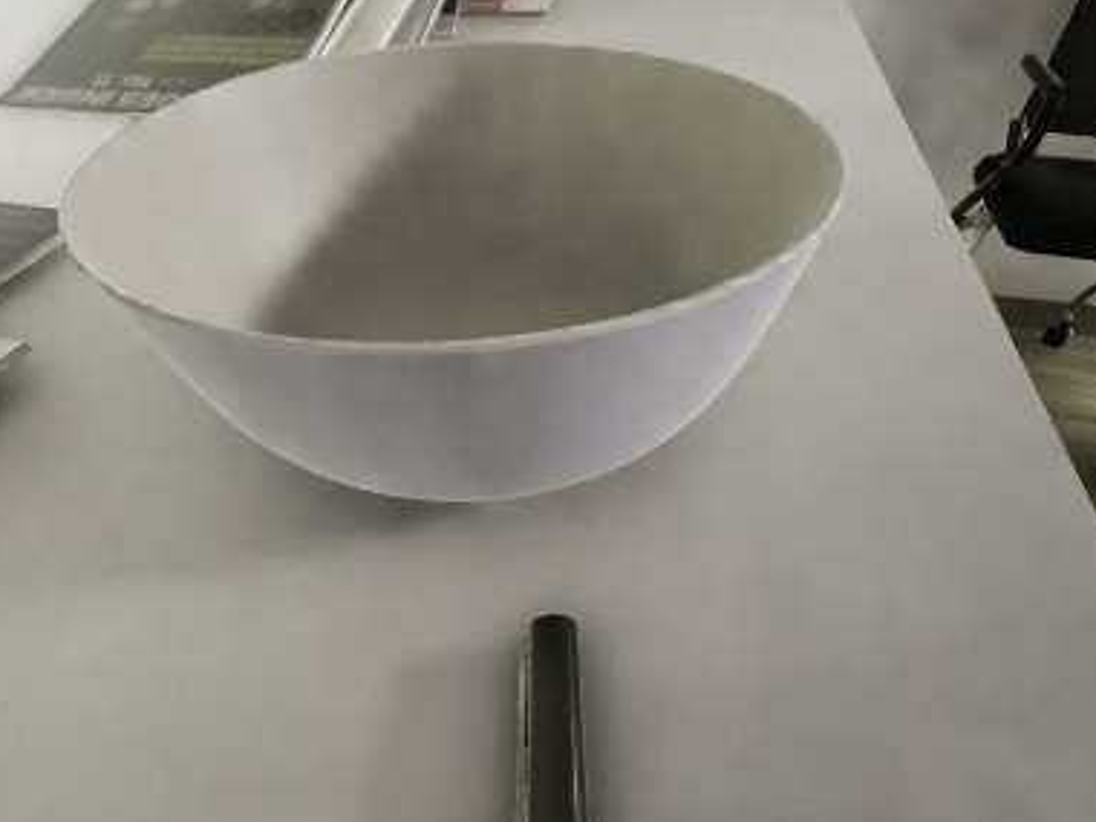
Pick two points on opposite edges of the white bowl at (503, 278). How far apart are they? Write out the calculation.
Actual size ≈ 13.5 cm
Edge pixels: (77, 271), (801, 271)
Size in the image = 801 - 77 = 724 px
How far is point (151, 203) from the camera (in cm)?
14.2
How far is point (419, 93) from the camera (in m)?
0.192
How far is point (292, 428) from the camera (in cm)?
10.0
